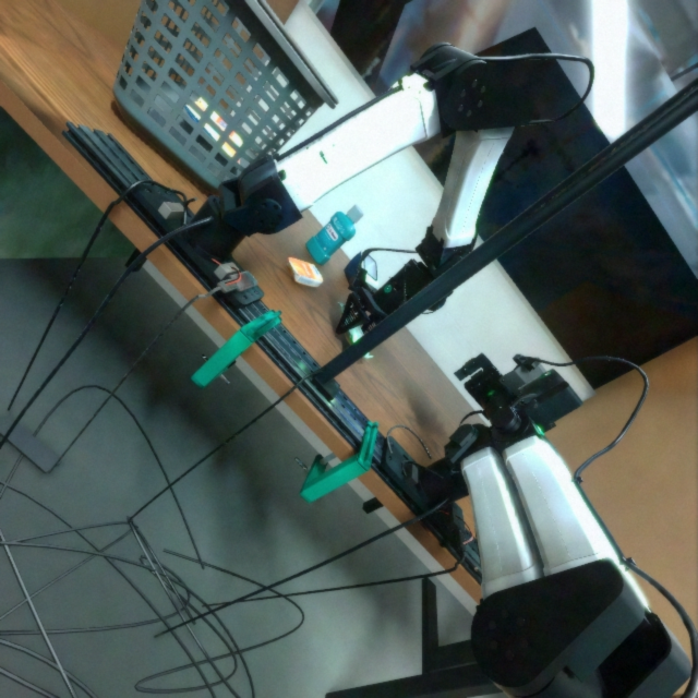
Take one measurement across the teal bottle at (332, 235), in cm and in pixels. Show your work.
Physical size ≈ 13.8 cm
Edges: (311, 257), (349, 219)
Size in pixels = √((349 − 311)² + (257 − 219)²) = 54 px
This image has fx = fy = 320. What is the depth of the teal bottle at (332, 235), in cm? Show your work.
Depth = focal length × physical size ÷ size in pixels = 320 × 13.8 ÷ 54 = 81.8 cm
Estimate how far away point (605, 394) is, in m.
1.126
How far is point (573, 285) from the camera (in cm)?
108.3
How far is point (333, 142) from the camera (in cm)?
36.8
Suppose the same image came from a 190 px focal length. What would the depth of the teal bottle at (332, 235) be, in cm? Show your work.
Depth = focal length × physical size ÷ size in pixels = 190 × 13.8 ÷ 54 = 48.6 cm
